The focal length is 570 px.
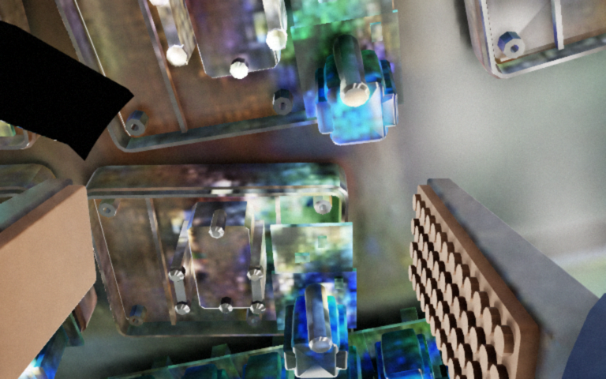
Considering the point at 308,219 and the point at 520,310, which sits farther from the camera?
the point at 308,219

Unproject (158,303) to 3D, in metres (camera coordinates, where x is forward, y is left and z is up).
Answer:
(0.233, 0.060, -0.047)

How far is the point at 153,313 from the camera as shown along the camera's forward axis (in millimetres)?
236

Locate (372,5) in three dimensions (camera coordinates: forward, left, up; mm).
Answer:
(152, -19, 49)

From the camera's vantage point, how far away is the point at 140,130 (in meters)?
0.182

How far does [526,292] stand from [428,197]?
38 millimetres

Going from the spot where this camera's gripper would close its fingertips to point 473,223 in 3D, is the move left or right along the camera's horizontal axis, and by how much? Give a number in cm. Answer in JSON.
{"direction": "right", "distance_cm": 3.5}

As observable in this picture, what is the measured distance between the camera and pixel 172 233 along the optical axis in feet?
0.698

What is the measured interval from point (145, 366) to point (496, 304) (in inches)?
9.57

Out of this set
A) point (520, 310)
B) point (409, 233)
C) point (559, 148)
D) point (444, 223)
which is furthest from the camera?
point (409, 233)

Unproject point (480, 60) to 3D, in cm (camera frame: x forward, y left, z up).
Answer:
(17.4, -5.5, 4.0)

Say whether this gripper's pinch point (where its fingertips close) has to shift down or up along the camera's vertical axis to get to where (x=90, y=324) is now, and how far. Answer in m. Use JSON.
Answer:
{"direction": "down", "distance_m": 0.055}

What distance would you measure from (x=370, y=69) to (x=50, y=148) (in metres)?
0.125

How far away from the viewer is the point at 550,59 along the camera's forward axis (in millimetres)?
168

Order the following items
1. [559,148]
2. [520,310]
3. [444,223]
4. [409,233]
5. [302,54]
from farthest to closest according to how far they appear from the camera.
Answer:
[409,233], [559,148], [302,54], [444,223], [520,310]

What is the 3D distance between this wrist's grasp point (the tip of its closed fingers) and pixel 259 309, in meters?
0.084

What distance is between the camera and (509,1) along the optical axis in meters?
0.165

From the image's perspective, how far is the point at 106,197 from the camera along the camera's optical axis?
0.636ft

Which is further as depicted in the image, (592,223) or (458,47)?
(592,223)

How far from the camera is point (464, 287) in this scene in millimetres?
73

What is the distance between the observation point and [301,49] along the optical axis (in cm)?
16.0

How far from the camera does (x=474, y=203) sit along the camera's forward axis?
0.093 m

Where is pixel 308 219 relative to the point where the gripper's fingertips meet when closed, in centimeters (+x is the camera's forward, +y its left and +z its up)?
(9.3, -1.2, -0.4)

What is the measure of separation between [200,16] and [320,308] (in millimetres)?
98

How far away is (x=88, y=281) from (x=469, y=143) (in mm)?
144

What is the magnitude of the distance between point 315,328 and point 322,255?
0.083 feet

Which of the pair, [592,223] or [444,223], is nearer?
[444,223]
